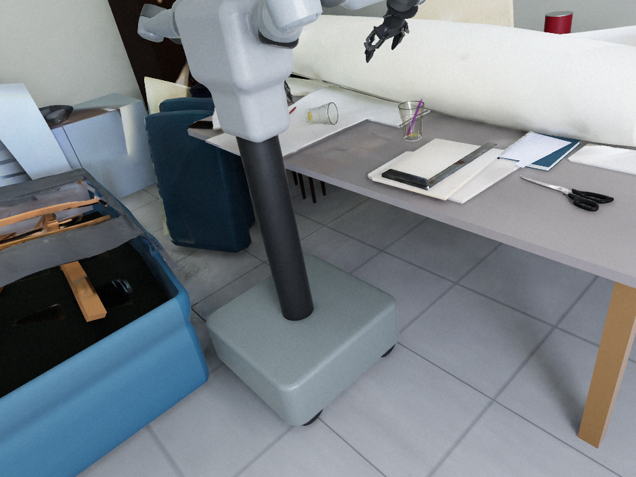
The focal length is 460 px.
(1) What distance is there between pixel (x=472, y=129) and the scissors seen at (x=577, y=199), in metres?
Solution: Best guess: 0.58 metres.
(2) What distance is there between the book seen at (x=544, y=161) and the cream rectangular slab seen at (x=427, y=160), in metres?
Solution: Best guess: 0.32 metres.
(3) What distance is there between pixel (x=110, y=281) and the grey steel square seen at (x=394, y=176), in metres?
Solution: Best guess: 1.52 metres.
(4) What distance is there between pixel (x=282, y=320) and pixel (x=215, y=14), in metres?
Solution: Best guess: 1.09 metres.
(5) What distance is there between pixel (x=175, y=312) and pixel (x=529, y=39), in metres?
Solution: Best guess: 1.48 metres.
(6) Check whether the distance from the camera to the cream rectangular slab seen at (x=427, y=160) is below 0.6 metres. True or false?
Solution: False.
